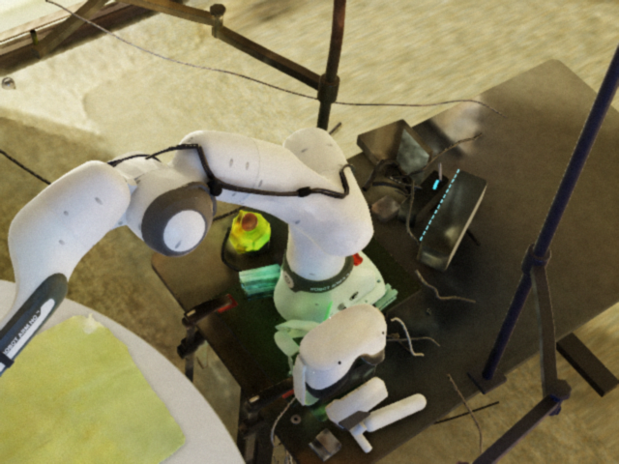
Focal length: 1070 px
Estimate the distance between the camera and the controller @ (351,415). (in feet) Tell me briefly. About 6.4 ft from the camera.
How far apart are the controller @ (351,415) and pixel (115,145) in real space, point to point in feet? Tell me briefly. My estimate is 5.5 ft.
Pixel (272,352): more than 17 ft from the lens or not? no
